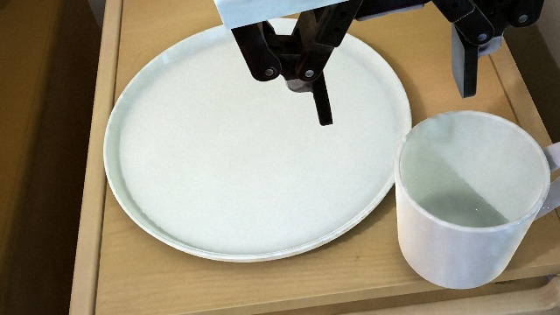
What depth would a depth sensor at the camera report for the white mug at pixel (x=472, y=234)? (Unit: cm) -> approximately 36.2 centimetres
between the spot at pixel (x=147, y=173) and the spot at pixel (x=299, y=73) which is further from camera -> the spot at pixel (x=147, y=173)
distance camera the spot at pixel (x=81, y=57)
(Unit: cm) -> approximately 82.0 centimetres
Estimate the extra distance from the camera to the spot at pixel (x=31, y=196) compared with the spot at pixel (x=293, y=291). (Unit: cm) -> approximately 15.1 centimetres
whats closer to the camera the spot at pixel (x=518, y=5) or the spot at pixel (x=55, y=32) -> the spot at pixel (x=518, y=5)
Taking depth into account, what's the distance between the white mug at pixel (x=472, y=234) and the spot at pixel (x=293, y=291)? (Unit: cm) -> approximately 15.1 centimetres
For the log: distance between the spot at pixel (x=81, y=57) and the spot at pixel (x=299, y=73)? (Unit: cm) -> approximately 60.0 centimetres
